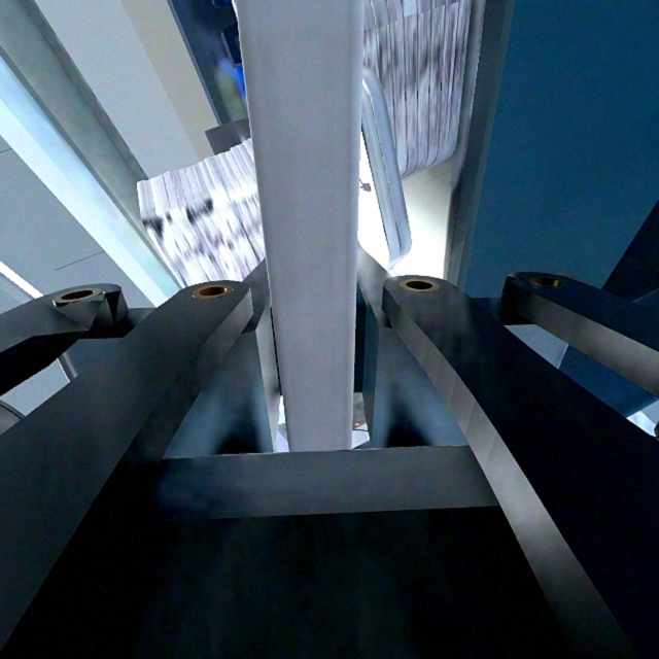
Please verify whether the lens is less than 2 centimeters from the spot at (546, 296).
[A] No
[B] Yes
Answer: A
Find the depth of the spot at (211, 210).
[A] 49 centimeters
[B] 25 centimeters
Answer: A
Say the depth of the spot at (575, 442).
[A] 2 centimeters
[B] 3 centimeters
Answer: A
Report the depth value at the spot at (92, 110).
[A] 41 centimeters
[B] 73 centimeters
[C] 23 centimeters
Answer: B
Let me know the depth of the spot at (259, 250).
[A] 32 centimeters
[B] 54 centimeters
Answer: B
